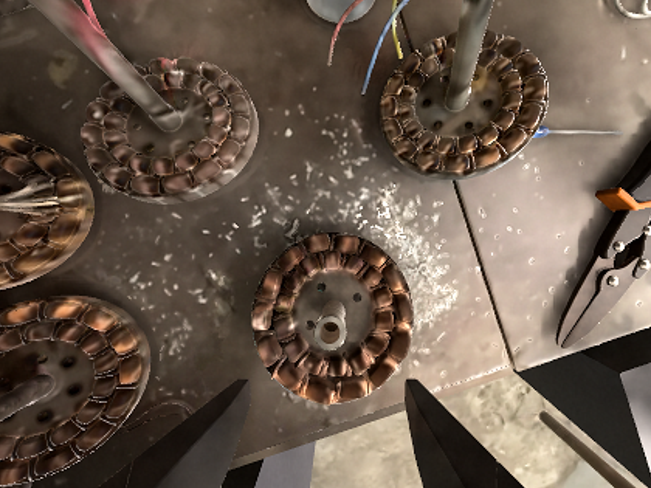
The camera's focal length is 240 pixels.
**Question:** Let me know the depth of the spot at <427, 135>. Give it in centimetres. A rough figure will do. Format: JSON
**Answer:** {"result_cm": 19}

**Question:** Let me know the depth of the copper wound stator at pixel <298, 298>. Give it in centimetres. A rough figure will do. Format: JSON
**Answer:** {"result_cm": 22}

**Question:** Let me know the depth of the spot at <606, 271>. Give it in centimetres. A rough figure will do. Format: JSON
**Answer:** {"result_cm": 21}

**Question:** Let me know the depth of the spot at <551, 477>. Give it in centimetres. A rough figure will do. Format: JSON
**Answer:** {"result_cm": 118}

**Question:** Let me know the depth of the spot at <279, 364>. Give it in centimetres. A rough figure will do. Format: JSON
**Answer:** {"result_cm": 20}

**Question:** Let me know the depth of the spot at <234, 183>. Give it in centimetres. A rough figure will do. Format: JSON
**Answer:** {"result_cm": 25}

